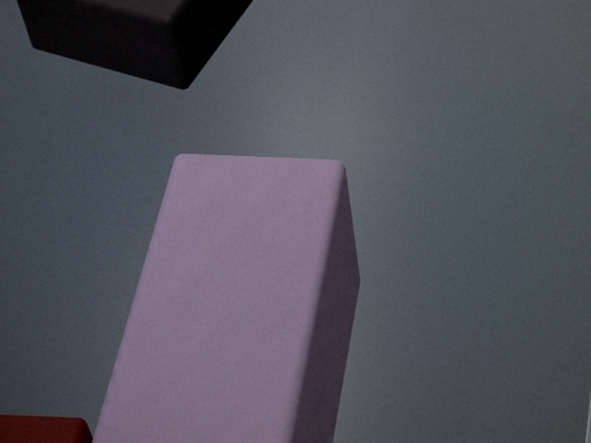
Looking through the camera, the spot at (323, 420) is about 74.3 centimeters away.
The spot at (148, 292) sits 72.8 centimeters from the camera.
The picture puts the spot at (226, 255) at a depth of 73.8 centimeters.
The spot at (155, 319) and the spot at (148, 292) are 1.7 centimeters apart.
